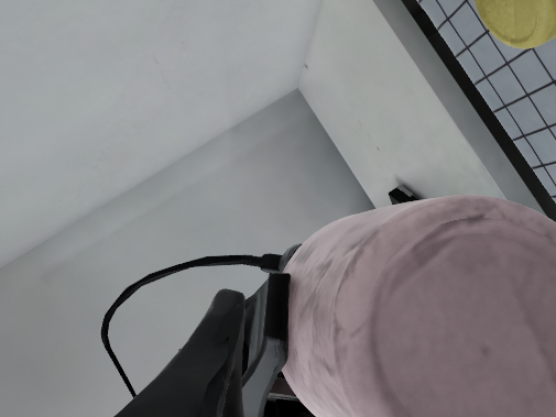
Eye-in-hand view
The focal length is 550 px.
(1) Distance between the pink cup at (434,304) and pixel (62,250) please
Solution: Around 127.0 cm.
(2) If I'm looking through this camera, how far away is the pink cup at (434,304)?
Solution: Around 10.7 cm.
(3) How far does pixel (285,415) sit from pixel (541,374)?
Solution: Around 12.7 cm.
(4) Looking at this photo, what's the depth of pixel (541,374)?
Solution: Around 10.6 cm.
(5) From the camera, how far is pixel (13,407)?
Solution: Around 121.4 cm.
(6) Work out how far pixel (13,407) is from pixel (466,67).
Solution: Around 116.8 cm.
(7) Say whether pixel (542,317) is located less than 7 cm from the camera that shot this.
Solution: Nope.
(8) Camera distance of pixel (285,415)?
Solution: Around 21.3 cm.
